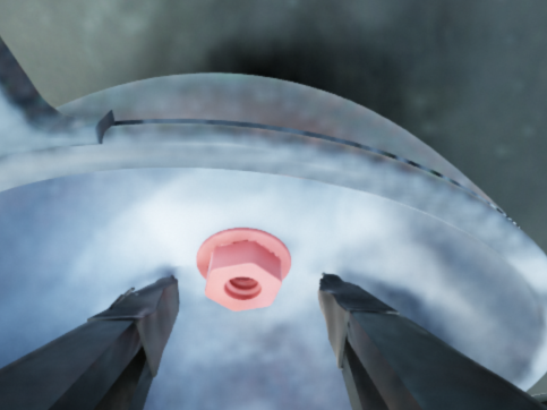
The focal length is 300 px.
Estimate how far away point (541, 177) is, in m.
0.092
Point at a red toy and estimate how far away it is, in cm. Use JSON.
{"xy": [259, 263], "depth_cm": 9.4}
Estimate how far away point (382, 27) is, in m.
0.066
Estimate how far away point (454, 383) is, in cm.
5.0
